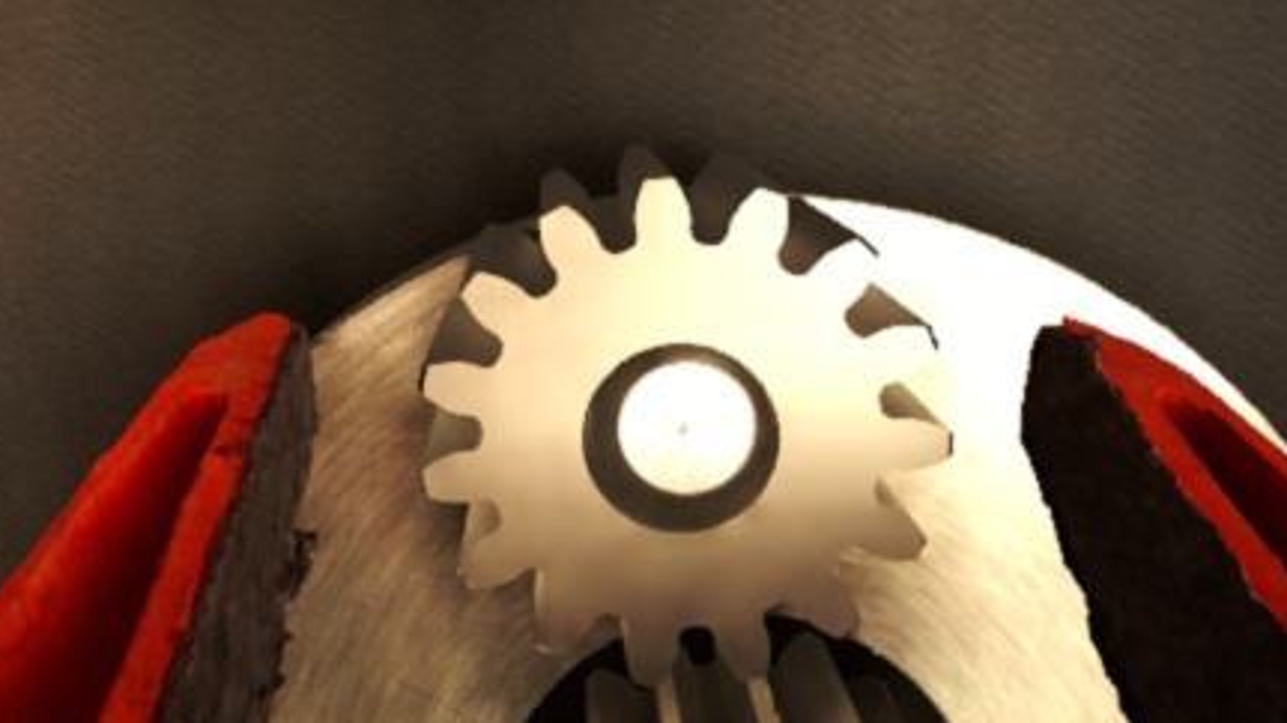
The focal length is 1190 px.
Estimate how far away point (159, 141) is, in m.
0.13
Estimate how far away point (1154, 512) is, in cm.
7.4
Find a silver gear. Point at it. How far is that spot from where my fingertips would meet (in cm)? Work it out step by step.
Where the fingertips would meet: at (661, 377), depth ~ 10.0 cm
Silver gear: at (541, 488), depth ~ 9.5 cm
Forward = object depth - fingertip depth = 9.5 - 10.0 = -0.5 cm
Right of the fingertips ~ -1.0 cm
Down from the fingertips ~ 0.8 cm
Straight-line distance = sqrt(forward**2 + right**2 + down**2) = sqrt((-0.5)**2 + (-1.0)**2 + 0.8**2) = 1.4 cm
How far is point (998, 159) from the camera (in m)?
0.12
